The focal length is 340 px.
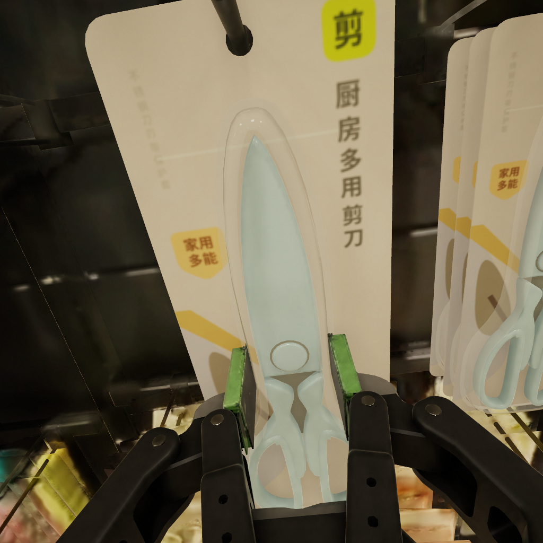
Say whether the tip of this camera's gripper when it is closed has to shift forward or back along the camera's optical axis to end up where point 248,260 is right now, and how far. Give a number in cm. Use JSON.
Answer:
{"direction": "back", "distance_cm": 2.8}

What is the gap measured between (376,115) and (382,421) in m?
0.10

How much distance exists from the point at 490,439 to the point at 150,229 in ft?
0.43

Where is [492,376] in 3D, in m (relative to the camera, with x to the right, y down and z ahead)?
(0.171, 0.081, 0.262)

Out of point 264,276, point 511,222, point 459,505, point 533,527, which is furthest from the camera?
point 511,222

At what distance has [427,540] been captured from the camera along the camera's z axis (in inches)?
12.18

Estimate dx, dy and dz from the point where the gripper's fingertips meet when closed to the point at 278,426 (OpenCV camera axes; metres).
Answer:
(-0.005, 0.038, 0.012)

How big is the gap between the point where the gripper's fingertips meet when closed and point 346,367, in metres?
0.04

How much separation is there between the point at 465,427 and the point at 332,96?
4.30 inches

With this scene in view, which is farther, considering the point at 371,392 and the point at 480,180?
the point at 480,180

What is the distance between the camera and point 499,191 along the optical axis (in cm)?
20.2

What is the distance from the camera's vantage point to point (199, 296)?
0.15 meters

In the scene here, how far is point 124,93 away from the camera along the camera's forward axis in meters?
0.11

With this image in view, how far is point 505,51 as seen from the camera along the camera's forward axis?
172mm

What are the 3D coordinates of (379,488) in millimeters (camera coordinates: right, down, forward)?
(26, 52, 81)

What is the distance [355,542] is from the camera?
2.83 inches

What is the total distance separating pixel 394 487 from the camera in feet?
0.27

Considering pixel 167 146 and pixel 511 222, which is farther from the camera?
pixel 511 222

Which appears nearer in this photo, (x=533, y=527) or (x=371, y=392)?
(x=533, y=527)

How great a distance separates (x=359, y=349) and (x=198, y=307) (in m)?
0.08

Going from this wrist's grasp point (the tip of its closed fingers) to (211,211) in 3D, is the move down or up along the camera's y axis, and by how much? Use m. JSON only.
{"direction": "up", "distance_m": 0.063}

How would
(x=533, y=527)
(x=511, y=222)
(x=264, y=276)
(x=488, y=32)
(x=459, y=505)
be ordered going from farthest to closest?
(x=511, y=222)
(x=488, y=32)
(x=264, y=276)
(x=459, y=505)
(x=533, y=527)

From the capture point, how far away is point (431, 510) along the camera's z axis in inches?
11.70

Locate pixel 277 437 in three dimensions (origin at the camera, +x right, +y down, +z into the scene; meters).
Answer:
(0.003, 0.085, 0.174)

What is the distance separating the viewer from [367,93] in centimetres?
11.1

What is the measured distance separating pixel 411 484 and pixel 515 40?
37.3cm

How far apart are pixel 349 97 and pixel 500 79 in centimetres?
12.3
